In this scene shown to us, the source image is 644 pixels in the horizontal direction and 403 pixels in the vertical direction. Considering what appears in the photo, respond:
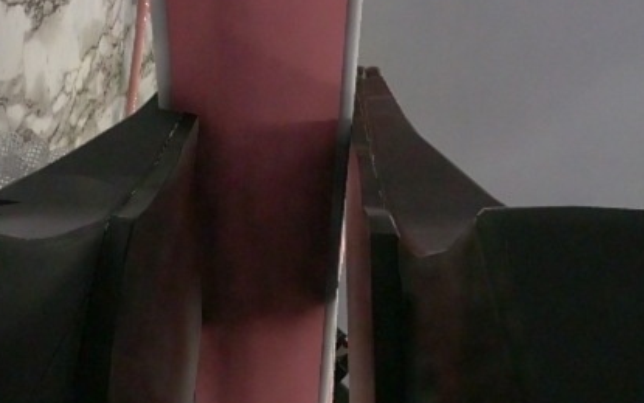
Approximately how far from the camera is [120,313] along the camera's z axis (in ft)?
0.228

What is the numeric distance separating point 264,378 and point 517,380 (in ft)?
0.372

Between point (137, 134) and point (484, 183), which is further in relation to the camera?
point (484, 183)

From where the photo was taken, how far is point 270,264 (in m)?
0.126

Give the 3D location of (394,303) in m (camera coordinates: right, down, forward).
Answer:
(0.007, 0.010, 0.074)

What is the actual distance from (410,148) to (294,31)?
0.022 m

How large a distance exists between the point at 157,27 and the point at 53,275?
5.3 cm

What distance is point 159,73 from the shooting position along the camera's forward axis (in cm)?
10.7

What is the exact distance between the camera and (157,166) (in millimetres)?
91

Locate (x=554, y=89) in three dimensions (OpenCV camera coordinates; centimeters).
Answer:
(33.1, -16.0, 109.0)

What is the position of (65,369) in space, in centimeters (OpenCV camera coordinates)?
(-2.1, 1.4, 6.5)

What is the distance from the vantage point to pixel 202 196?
4.66 inches

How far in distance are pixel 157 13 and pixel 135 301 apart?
4.3cm

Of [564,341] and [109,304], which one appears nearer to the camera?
[564,341]

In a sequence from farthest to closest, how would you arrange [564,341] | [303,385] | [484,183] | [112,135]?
[484,183] > [303,385] > [112,135] > [564,341]

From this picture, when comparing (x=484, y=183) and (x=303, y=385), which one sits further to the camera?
(x=484, y=183)

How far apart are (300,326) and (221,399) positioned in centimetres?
2.4

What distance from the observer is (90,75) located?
521mm

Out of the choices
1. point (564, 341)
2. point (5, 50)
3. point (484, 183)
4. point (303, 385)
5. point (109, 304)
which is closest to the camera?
point (564, 341)

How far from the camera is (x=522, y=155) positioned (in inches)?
43.97

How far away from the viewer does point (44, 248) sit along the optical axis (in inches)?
2.18

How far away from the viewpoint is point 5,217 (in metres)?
0.074

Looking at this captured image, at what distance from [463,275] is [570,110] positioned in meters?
1.122
